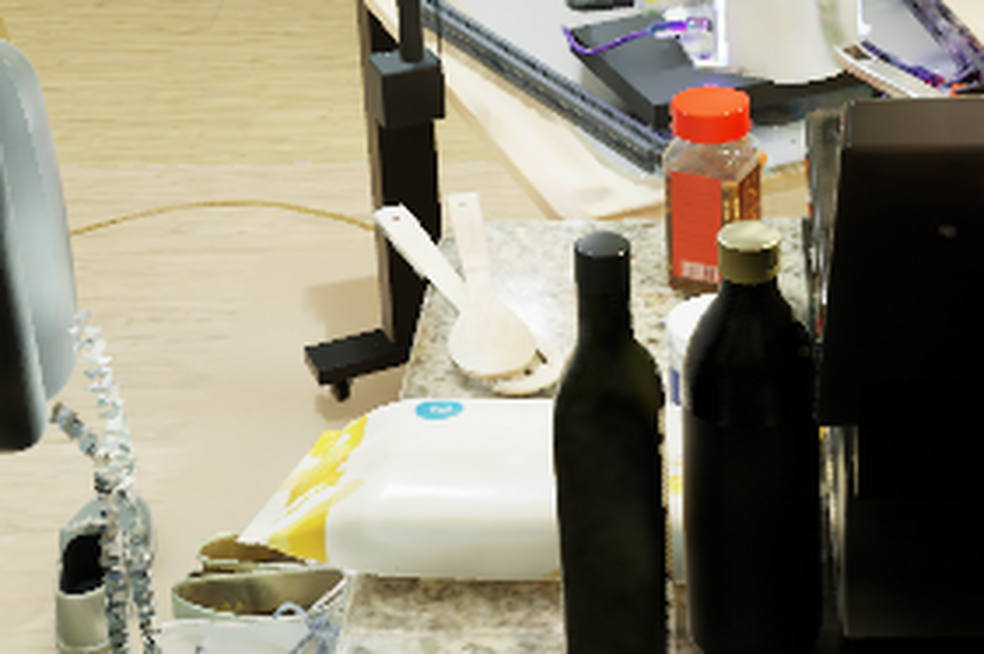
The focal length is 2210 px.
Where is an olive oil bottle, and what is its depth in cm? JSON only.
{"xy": [744, 344], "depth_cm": 116.0}
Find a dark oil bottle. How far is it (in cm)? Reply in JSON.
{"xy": [604, 547], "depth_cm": 116.2}
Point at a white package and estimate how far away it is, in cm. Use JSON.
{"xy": [428, 487], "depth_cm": 130.1}
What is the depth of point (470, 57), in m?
2.23
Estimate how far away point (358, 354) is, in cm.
302.8
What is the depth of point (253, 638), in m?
1.84
